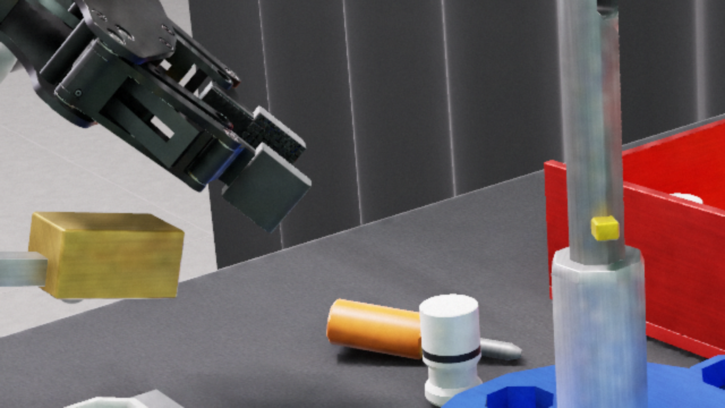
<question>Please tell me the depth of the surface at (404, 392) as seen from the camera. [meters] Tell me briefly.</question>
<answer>Around 0.593 meters.</answer>
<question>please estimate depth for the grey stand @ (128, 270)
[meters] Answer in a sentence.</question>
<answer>It's 0.523 meters away.</answer>
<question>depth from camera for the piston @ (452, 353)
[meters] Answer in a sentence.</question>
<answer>The depth is 0.571 meters.</answer>
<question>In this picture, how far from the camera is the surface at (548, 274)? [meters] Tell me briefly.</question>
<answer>Somewhere near 0.681 meters.</answer>
